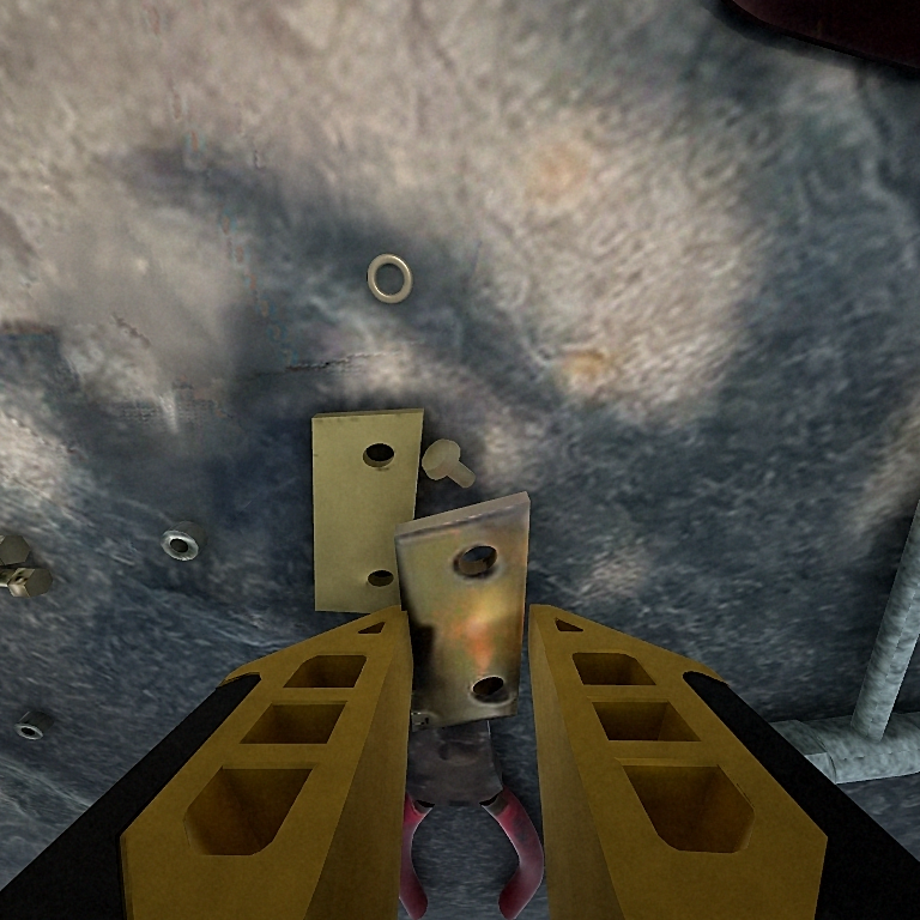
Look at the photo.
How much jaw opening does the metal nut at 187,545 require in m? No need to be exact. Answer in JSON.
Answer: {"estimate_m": 0.01}
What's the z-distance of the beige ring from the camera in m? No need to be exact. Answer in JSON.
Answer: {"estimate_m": 0.09}
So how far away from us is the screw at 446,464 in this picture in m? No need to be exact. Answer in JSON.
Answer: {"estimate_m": 0.09}
